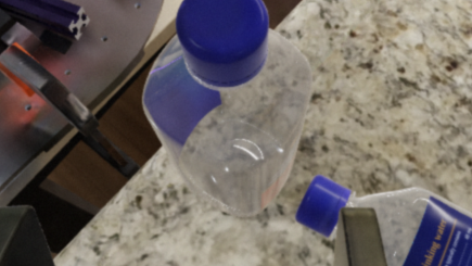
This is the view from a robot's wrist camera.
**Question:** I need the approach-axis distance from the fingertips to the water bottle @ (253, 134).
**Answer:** roughly 0.079 m

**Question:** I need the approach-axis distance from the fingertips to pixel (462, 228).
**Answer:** roughly 0.102 m

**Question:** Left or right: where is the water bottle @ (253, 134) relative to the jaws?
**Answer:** right

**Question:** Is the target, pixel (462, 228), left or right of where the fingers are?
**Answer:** right

